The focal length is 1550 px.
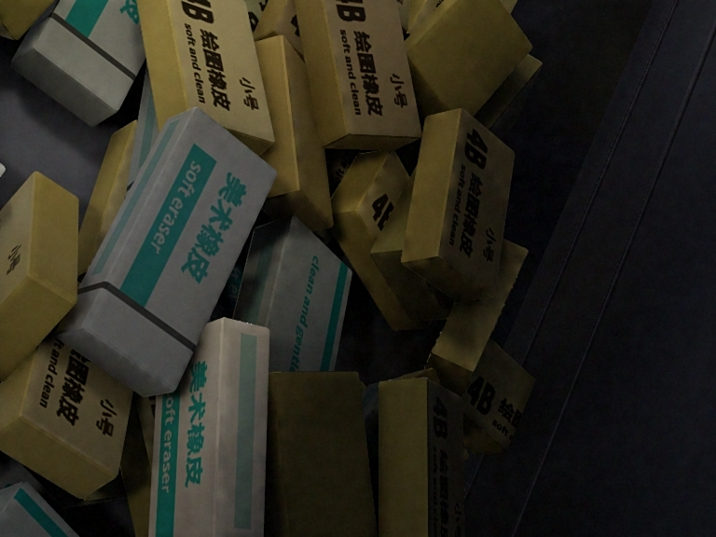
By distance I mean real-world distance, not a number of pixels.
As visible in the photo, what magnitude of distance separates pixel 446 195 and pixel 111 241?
0.08 metres

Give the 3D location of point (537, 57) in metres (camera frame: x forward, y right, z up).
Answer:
(0.425, 0.049, 0.058)

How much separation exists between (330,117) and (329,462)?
81 mm

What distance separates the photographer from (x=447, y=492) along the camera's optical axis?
11.99 inches

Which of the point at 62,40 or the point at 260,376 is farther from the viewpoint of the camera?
the point at 62,40

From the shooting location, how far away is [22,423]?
0.866ft

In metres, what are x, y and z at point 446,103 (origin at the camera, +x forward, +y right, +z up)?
(0.352, 0.020, 0.037)

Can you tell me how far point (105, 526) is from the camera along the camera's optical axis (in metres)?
0.31

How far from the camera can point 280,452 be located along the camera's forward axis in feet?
0.93

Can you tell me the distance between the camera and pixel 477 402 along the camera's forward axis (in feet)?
1.19

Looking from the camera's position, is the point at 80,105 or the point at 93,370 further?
the point at 80,105

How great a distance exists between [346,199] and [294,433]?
7.4 cm

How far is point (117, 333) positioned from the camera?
27.5 centimetres

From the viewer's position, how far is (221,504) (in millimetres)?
274

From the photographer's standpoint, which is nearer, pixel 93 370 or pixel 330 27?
pixel 93 370

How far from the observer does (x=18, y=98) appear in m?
0.32

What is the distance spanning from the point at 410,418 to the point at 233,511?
1.69 inches

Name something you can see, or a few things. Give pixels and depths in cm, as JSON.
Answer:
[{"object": "yellow eraser", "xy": [445, 232], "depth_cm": 33.0}, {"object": "white eraser", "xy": [179, 278], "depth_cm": 28.6}]
